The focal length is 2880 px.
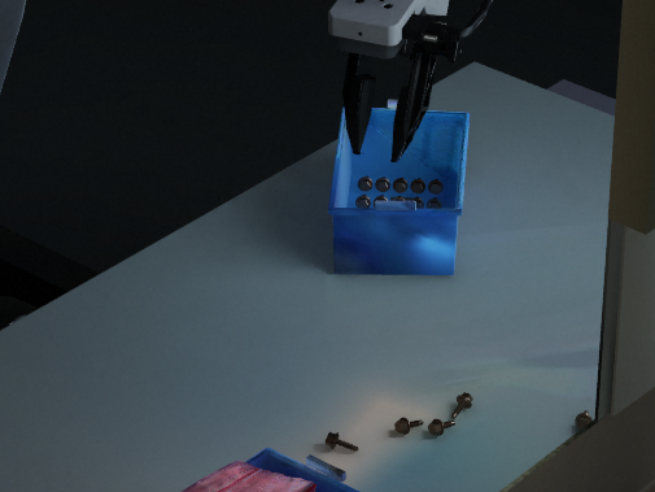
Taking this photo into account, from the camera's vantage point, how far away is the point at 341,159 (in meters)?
2.039

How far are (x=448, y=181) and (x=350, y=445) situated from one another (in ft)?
1.138

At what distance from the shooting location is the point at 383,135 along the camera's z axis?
2.105 m

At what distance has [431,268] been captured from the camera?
2.001m

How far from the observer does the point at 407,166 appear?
211.5cm

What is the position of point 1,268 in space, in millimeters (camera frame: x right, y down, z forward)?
(-386, 26, 3413)

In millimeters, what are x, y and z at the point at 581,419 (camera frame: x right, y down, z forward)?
(162, 111, 1840)

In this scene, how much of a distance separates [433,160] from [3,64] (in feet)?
1.268

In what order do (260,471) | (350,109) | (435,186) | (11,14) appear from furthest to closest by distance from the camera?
(435,186) → (350,109) → (11,14) → (260,471)

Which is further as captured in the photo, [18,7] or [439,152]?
[439,152]

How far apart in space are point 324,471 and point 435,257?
0.325 m

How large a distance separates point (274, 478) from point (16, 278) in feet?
5.688

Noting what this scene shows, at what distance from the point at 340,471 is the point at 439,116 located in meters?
0.460

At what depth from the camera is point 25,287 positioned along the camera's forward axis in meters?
3.376

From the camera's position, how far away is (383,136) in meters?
2.105

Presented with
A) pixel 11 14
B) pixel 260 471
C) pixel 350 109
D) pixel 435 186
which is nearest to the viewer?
pixel 260 471

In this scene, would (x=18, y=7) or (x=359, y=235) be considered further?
(x=359, y=235)

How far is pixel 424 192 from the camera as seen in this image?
6.883 feet

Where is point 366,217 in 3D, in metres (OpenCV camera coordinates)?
(0.027, -0.020, 1.979)

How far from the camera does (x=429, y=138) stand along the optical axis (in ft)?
6.897

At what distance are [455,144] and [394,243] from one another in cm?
14.2

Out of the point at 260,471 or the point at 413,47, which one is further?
the point at 413,47

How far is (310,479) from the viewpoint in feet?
5.625
